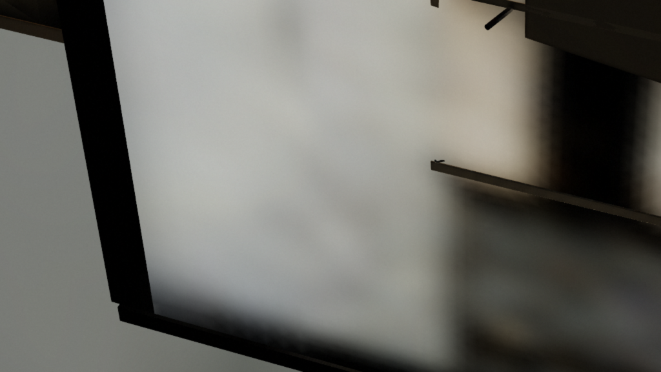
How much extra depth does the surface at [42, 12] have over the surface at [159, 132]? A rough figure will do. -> 1.3 m
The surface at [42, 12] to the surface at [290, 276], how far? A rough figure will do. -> 1.5 m
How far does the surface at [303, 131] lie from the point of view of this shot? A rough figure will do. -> 4.6 m
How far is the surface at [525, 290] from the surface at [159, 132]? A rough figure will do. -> 0.9 m
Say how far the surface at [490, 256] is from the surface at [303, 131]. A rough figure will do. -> 0.5 m
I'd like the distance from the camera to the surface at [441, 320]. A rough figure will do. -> 4.8 m
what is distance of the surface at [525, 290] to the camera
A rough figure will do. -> 4.6 m
